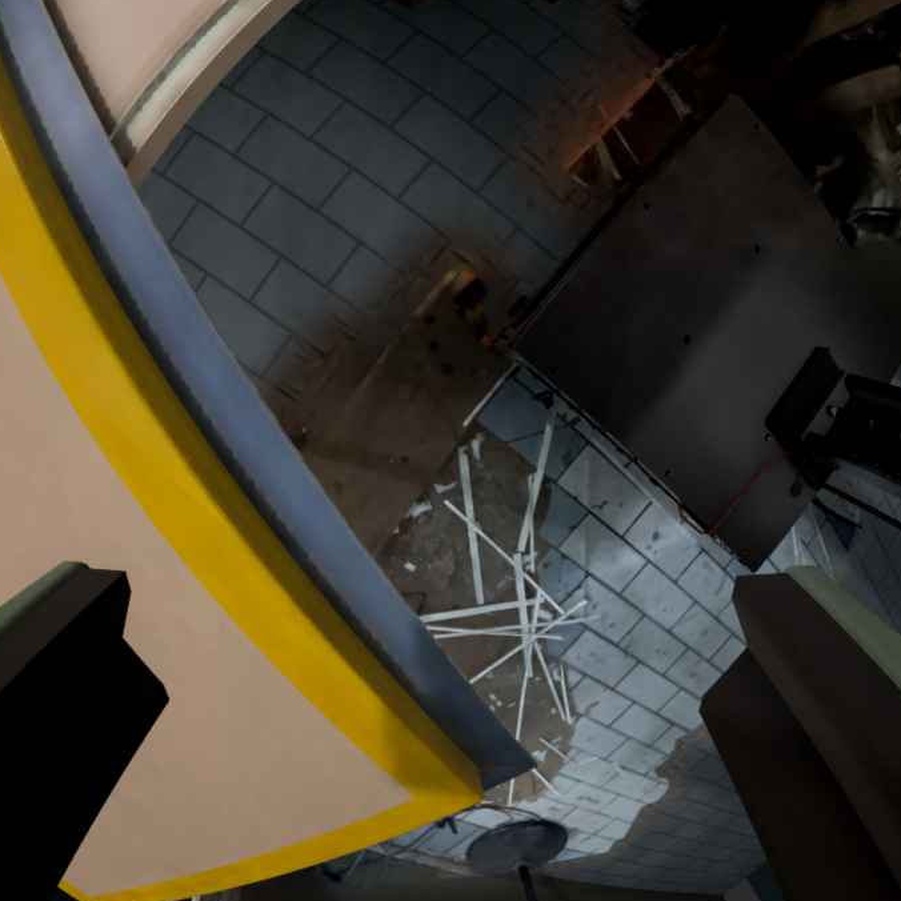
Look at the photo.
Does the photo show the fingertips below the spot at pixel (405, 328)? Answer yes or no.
yes

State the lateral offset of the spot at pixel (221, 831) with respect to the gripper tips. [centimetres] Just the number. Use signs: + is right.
-8.6

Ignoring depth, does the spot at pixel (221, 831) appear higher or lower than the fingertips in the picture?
lower

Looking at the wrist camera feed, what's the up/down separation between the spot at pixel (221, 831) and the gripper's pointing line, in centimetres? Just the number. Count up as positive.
-12.7

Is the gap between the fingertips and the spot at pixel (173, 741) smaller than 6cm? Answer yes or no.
no

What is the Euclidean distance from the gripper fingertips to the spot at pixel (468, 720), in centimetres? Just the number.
11.3

